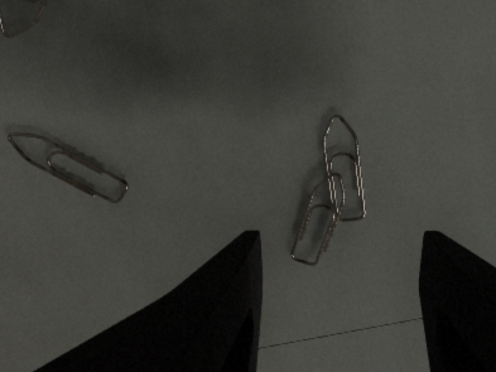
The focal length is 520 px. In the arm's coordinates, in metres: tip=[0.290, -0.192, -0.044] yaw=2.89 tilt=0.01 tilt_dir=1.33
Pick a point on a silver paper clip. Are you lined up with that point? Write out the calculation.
Silver paper clip: pixel (355, 164)
Spot straight below the gripper: (336, 176)
Gap right in the image ~ 0.004 m
Gap up in the image ~ 0.005 m
Image right, in the arm's axes = (cos(yaw), sin(yaw)) = (cos(2.89), sin(2.89)) = (-0.969, 0.249)
Image up, in the arm's axes = (-sin(yaw), cos(yaw)) = (-0.249, -0.969)
Move = gap right * image right + gap up * image up = 0.004 * (-0.969, 0.249) + 0.005 * (-0.249, -0.969) = (-0.005, -0.004) m
Target = tip + move = (0.290, -0.192) + (-0.005, -0.004) = (0.285, -0.196) m
Distance to move = sqrt((-0.005)**2 + (-0.004)**2) = 0.006 m
Lined up (within 0.02 m)? 0.006 < 0.02, so yes
